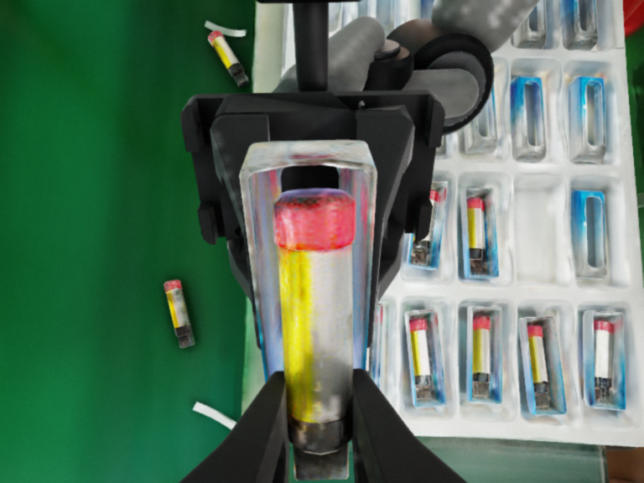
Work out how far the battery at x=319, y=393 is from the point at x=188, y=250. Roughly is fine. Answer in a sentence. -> The battery at x=319, y=393 and the point at x=188, y=250 are 43 cm apart.
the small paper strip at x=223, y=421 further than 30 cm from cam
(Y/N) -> Y.
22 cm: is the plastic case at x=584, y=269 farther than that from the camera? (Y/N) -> Y.
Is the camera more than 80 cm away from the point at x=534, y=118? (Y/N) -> N.
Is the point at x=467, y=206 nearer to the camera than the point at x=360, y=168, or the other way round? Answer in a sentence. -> In the comparison between the point at x=360, y=168 and the point at x=467, y=206, the closer to the camera is the point at x=360, y=168.
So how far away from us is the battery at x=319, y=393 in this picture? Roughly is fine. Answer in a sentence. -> The distance between the lens and the battery at x=319, y=393 is 10 cm.
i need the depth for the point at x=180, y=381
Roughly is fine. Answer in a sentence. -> The estimated depth of the point at x=180, y=381 from the camera is 48 cm.
